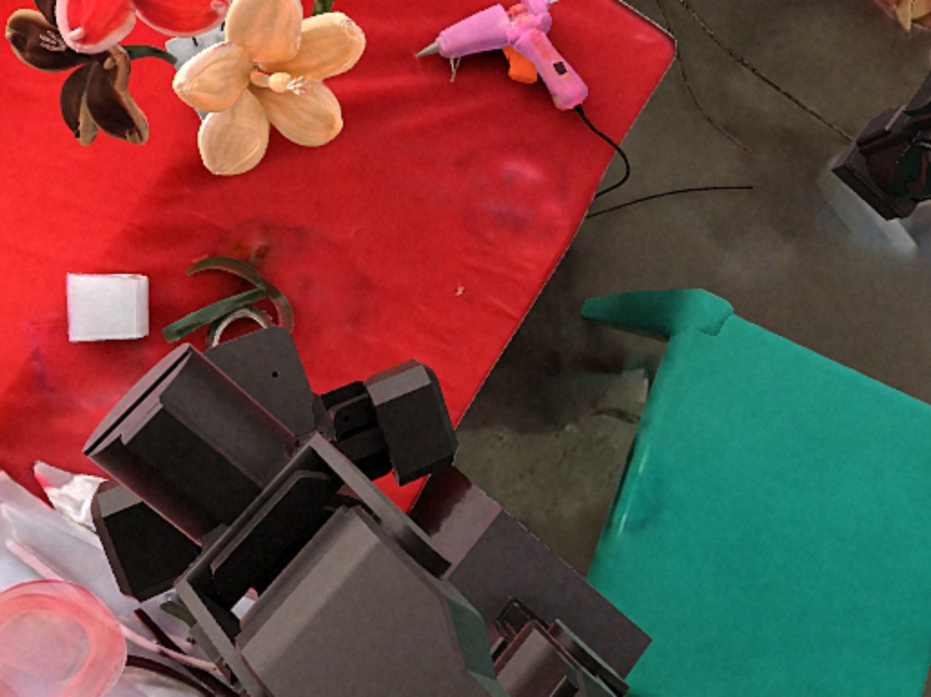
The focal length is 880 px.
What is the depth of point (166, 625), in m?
0.65
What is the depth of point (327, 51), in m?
0.54
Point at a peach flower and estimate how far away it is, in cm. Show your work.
Position in the image: (276, 20)
Endpoints: (207, 168), (327, 12)
Size in pixels = √((327 − 207)² + (168 − 12)²) = 197 px
True size ≈ 12.0 cm
Depth = focal length × true size ÷ size in pixels = 880 × 12.0 ÷ 197 = 53.6 cm
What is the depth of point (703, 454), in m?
0.86
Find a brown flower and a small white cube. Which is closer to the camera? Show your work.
Brown flower: at (100, 77), depth ≈ 58.4 cm
Small white cube: at (93, 298), depth ≈ 65.4 cm
Comparison: 58.4 < 65.4
Answer: brown flower
